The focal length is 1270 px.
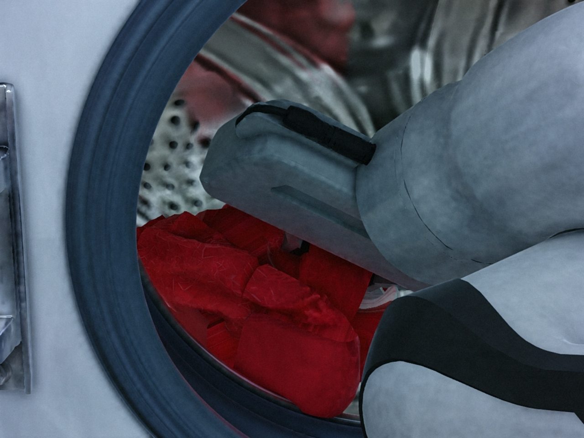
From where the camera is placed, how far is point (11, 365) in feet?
1.799

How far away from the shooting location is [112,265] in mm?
531

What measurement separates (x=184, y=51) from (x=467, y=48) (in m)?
0.447

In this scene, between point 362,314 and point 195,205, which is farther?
point 195,205

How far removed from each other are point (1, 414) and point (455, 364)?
0.726ft

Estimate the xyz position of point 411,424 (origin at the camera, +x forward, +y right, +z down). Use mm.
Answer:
(460, 43, 74)

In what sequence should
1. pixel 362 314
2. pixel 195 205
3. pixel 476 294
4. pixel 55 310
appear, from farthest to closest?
pixel 195 205, pixel 362 314, pixel 55 310, pixel 476 294

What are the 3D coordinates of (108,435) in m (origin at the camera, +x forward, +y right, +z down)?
(0.573, -0.083, 0.098)

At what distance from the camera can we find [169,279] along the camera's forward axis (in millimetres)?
683

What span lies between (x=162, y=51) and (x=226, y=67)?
1.347 feet

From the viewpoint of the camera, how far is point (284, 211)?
645mm

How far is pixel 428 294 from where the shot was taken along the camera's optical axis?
0.475 meters

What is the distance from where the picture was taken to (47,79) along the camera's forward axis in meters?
0.497

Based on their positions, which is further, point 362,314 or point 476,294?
point 362,314

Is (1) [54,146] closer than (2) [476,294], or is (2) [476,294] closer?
(2) [476,294]

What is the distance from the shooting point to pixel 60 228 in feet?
1.729

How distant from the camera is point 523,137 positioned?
49.1 cm

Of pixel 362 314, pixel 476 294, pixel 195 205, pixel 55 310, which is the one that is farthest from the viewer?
pixel 195 205

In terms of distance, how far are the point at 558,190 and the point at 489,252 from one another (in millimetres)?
74

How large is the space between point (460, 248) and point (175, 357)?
0.153m

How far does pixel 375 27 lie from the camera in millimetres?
867

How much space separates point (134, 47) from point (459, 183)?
0.148 metres

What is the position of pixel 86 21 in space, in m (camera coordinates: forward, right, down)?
(0.488, -0.079, -0.076)
